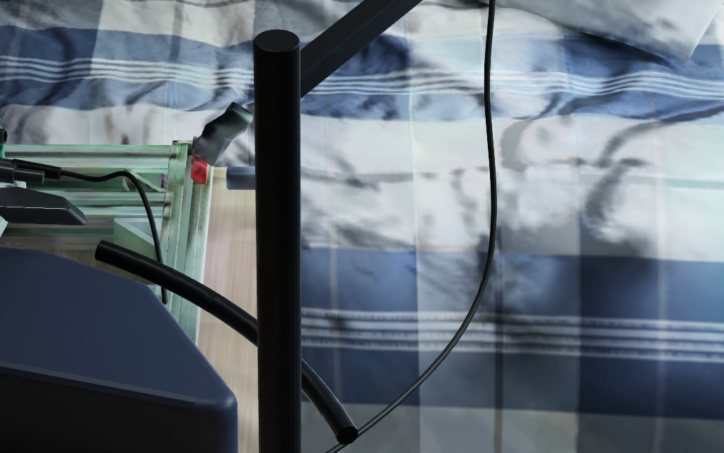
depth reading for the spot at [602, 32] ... 2.86m
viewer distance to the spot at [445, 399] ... 2.73m
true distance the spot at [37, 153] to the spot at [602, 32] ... 0.61m
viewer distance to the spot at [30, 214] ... 2.38m
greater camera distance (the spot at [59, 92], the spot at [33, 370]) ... the spot at [59, 92]
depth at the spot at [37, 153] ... 2.60m
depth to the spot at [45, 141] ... 2.72m
